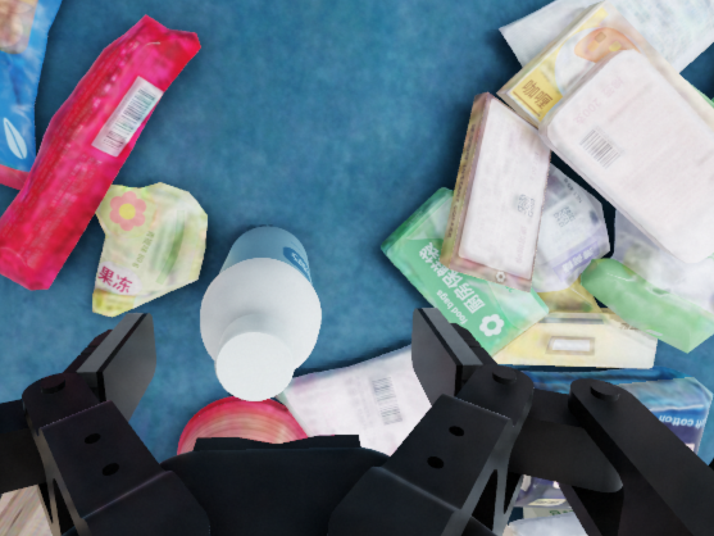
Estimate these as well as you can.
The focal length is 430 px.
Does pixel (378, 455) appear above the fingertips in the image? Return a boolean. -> False.
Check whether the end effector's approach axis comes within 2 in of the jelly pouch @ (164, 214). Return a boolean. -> False
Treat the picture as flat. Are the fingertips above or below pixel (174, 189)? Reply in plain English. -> In the picture, the fingertips are below pixel (174, 189).
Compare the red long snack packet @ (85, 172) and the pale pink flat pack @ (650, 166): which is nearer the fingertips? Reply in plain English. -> Of the pale pink flat pack @ (650, 166) and the red long snack packet @ (85, 172), the fingertips are closer to the red long snack packet.
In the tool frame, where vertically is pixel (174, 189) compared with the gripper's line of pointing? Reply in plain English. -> In the end effector frame, the vertical misalignment between the approach axis and pixel (174, 189) is 0.9 in up.
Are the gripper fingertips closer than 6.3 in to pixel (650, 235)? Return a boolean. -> False
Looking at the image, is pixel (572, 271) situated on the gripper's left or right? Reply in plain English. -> For alignment with pixel (572, 271), the direction of travel is right.
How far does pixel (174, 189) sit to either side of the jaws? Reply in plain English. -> Measured sideways from the fingers, the position of pixel (174, 189) is 3.4 in to the left.
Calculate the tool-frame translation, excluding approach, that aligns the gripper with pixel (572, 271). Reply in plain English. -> Aligning the claw with pixel (572, 271) in the gripper's frame takes 8.8 in to the right and 1.7 in down.
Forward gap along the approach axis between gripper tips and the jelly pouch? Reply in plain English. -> The along-axis distance from the fingertips to the jelly pouch works out to 7.2 in.
